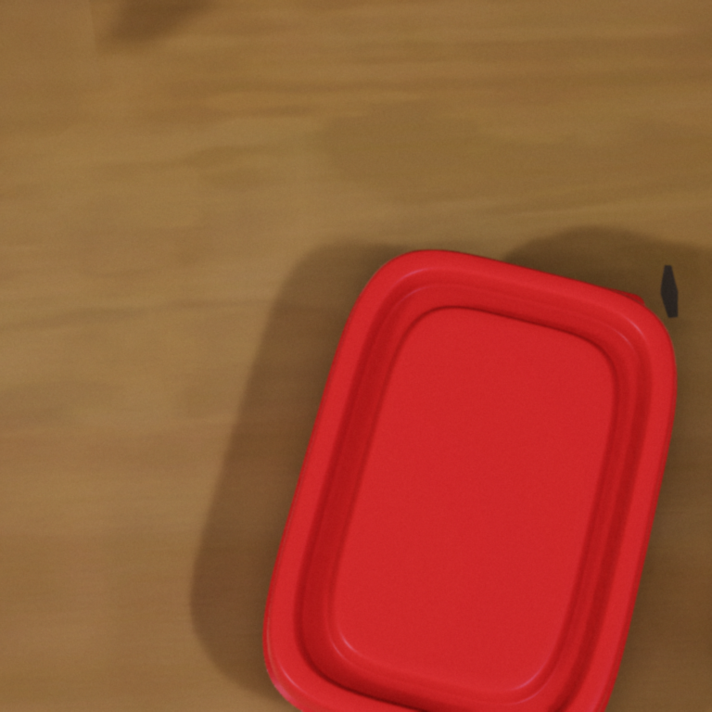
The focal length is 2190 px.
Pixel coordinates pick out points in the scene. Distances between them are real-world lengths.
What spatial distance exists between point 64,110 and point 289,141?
6.5 cm

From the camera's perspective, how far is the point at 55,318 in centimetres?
60.0

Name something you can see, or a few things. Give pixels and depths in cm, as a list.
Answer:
- red lid [412,525]: 54.3 cm

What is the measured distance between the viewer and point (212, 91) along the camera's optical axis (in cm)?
62.8

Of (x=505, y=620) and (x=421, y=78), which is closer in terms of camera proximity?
(x=505, y=620)

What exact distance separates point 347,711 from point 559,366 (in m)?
0.105

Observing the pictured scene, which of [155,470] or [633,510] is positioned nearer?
[633,510]

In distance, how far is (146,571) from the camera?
574 mm

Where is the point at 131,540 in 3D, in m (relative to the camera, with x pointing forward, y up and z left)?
(0.577, -0.048, 0.059)

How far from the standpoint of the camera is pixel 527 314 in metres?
0.570

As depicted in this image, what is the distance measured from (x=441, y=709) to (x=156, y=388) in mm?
124

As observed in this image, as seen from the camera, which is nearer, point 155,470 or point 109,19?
point 155,470

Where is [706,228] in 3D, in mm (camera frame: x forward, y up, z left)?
(616, 36, -98)

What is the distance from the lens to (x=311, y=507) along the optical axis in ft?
1.777

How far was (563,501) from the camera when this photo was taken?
546 mm

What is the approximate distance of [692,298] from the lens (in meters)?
0.608

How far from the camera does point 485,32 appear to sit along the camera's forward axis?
2.092 feet

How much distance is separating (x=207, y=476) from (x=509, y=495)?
87 mm
